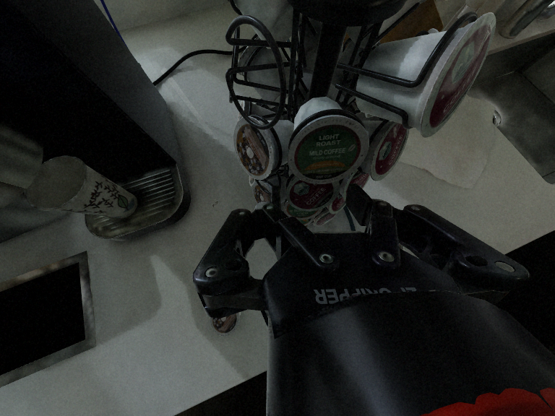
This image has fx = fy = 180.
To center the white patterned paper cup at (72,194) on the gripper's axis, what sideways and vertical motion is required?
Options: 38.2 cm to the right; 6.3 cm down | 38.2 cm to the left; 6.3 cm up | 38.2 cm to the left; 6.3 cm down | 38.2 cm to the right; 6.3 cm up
38.2 cm to the left; 6.3 cm down

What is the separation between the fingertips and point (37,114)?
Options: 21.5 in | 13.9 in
13.9 in

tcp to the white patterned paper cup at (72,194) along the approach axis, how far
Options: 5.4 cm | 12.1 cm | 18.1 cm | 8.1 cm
12.1 cm

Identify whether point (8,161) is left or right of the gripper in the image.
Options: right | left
left

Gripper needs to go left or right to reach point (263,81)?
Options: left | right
left

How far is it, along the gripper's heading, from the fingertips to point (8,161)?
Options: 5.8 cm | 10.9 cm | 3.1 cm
3.1 cm

